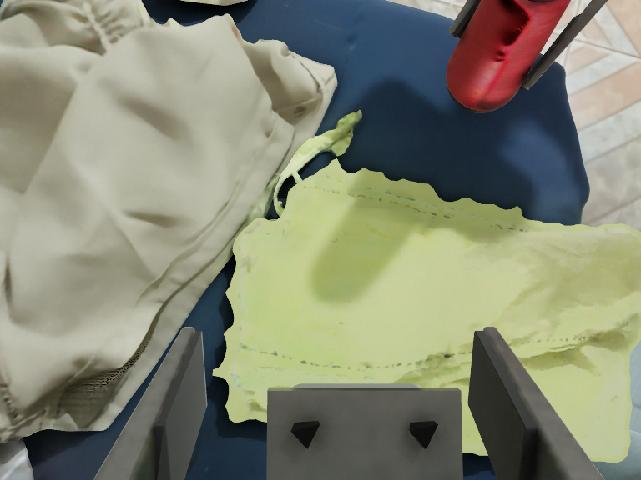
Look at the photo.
distance between the yellow green fabric strip near (307, 151) and the surface at (237, 240):
9.7 cm
the yellow green fabric strip near (307, 151) observed depth:
50.6 cm
depth at the surface at (164, 167):
44.4 cm
